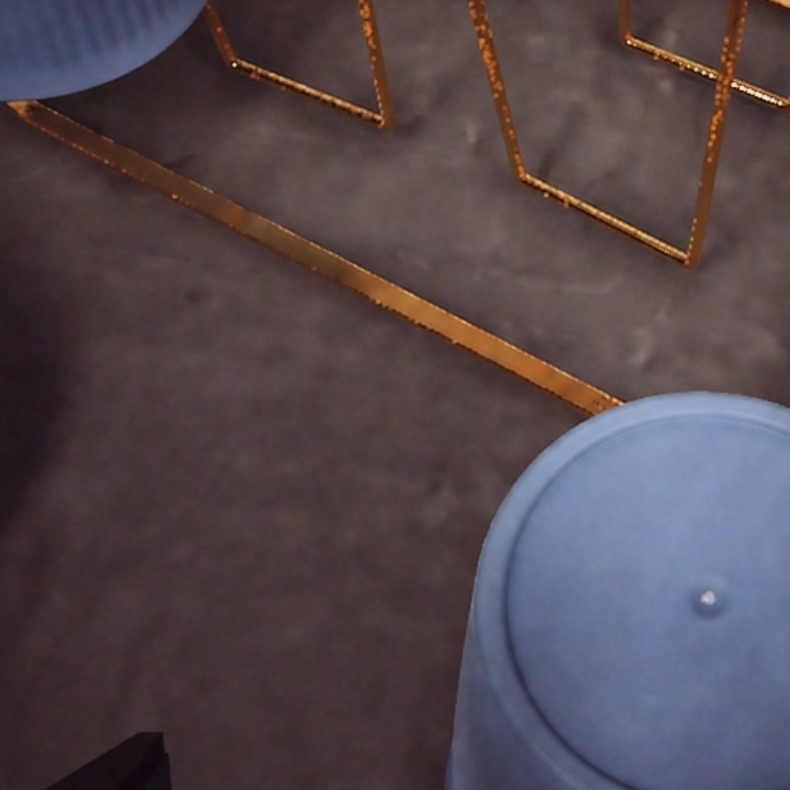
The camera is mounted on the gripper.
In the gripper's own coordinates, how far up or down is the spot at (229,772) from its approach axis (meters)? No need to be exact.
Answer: 0.08 down
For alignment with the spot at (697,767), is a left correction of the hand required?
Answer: no
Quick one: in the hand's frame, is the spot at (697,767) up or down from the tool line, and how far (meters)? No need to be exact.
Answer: 0.02 down
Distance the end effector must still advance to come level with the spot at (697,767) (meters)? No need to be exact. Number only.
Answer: 0.03
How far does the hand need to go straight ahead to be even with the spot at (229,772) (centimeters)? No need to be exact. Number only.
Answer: 12
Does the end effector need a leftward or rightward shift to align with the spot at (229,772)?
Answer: left
